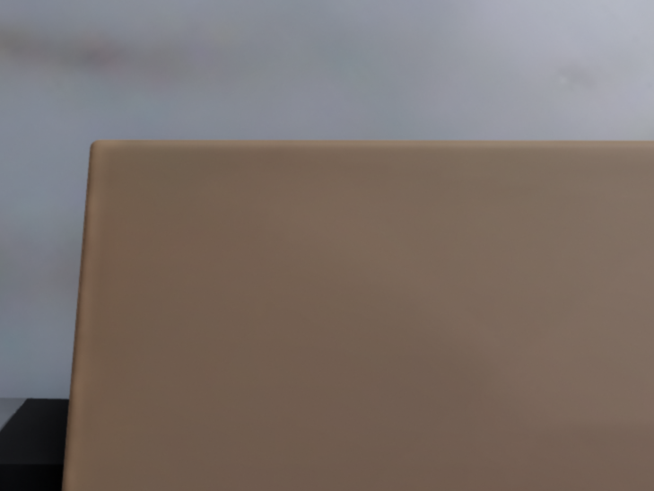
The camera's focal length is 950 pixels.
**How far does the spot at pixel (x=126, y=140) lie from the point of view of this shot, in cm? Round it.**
roughly 8 cm

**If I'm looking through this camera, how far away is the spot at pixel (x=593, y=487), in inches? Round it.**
roughly 3 in

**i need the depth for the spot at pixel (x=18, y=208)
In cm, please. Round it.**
roughly 17 cm

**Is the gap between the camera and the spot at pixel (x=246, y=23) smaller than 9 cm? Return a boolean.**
false

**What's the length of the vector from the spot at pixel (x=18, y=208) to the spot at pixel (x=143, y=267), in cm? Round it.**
roughly 10 cm

